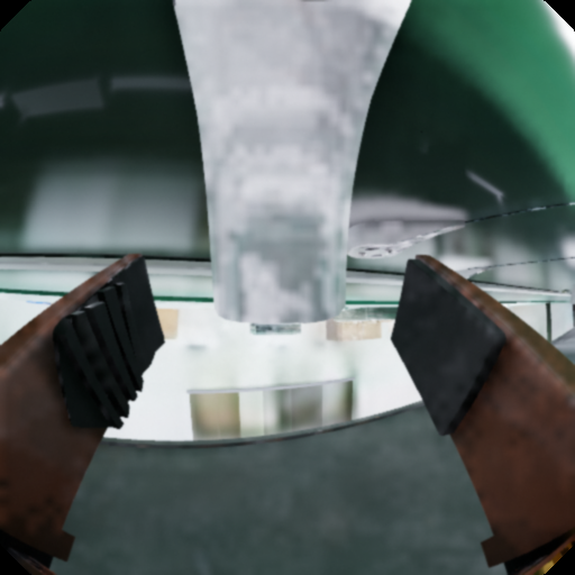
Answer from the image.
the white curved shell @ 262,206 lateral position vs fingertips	Left: 3 millimeters
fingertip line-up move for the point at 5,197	Left: 171 millimeters, then up: 45 millimeters
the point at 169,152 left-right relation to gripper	Left
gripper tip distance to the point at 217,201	30 millimeters
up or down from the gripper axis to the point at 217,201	Up
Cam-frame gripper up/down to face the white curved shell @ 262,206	Up
